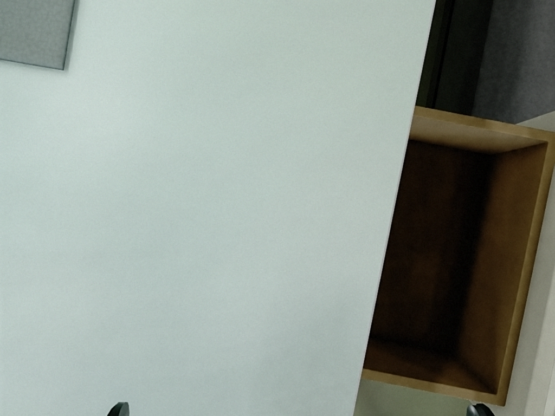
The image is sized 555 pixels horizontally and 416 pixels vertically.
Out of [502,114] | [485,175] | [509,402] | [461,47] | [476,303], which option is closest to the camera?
[509,402]

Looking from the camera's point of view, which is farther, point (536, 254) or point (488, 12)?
point (488, 12)

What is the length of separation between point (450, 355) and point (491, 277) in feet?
0.382

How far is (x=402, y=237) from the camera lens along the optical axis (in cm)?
50.3

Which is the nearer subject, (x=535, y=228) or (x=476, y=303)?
(x=535, y=228)

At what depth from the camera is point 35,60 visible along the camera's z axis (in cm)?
16.2

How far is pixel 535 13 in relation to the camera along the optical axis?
2.030 feet

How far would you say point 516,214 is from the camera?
422 millimetres

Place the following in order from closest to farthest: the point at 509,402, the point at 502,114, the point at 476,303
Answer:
the point at 509,402 → the point at 476,303 → the point at 502,114

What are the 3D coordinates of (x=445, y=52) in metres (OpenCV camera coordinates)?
(0.315, -0.292, 0.784)

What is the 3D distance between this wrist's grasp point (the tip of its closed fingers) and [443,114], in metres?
0.345

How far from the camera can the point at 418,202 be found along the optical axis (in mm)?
502

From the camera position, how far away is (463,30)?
2.327 feet

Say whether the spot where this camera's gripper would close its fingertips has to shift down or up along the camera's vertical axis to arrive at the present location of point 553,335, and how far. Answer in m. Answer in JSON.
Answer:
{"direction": "down", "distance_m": 0.065}

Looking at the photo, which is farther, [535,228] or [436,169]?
[436,169]

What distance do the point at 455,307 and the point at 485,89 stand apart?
13.57 inches

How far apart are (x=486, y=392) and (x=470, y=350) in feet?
0.221

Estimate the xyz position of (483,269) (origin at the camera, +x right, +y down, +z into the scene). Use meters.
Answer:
(0.230, 0.069, 0.466)

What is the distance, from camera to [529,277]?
15.47 inches

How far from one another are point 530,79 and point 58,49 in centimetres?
66.1

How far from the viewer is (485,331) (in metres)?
0.436

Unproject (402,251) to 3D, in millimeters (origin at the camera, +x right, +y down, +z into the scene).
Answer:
(151, 53, 503)

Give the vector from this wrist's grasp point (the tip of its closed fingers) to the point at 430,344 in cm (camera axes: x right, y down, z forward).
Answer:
(18.0, 11.9, 39.1)

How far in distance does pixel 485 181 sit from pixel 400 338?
0.705 ft

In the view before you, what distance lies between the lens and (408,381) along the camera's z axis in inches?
15.58

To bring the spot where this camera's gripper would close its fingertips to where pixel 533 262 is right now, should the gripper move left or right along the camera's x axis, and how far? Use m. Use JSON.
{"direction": "right", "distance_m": 0.235}

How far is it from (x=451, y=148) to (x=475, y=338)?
21.8cm
